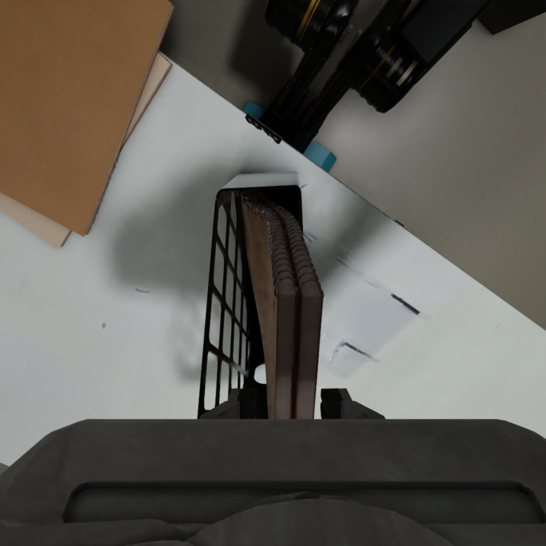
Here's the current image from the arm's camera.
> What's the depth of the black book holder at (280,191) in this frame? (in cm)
Close to 38.5cm.
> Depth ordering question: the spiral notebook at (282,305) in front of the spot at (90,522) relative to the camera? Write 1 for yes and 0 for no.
0
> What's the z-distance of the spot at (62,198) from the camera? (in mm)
Depth: 385mm.
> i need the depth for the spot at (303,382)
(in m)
It's roughly 0.164m from the lens.
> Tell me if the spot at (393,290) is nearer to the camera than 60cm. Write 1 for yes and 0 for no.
1
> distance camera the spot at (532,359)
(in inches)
It's roughly 18.3in from the lens.
